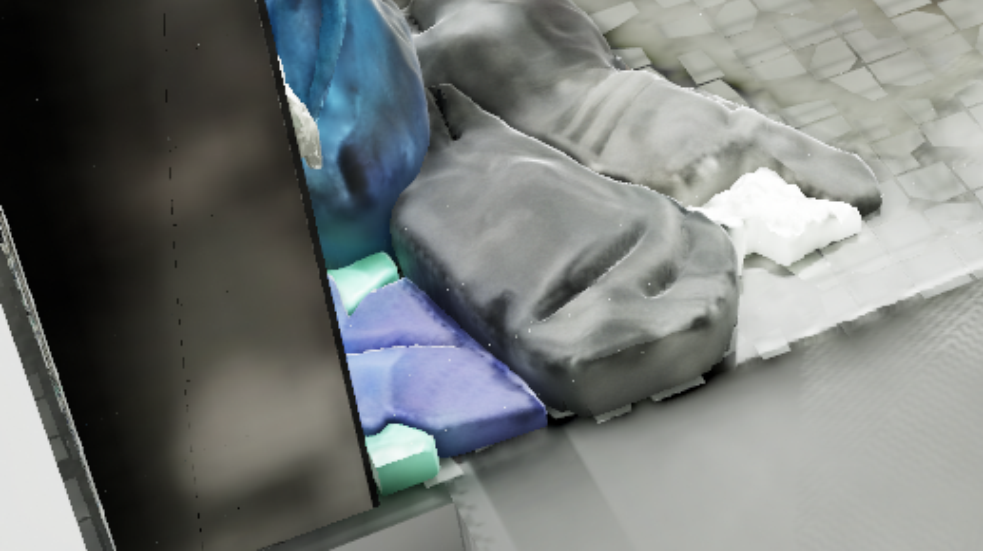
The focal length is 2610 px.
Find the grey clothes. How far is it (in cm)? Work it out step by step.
Position in the image: (531, 266)
Edges: (399, 194), (722, 358)
Size in the image = √((722 − 399)² + (358 − 194)²) = 362 px
Actual size ≈ 32.5 cm
Depth = focal length × actual size / size in the image = 2610 × 32.5 / 362 = 234.3 cm
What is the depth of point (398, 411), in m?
2.132
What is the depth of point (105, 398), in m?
1.929
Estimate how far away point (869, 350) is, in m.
2.193
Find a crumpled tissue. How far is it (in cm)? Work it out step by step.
Position in the image: (750, 208)
Edges: (754, 172), (796, 260)
Size in the image = √((796 − 754)² + (260 − 172)²) = 98 px
Actual size ≈ 8.6 cm
Depth = focal length × actual size / size in the image = 2610 × 8.6 / 98 = 229.0 cm
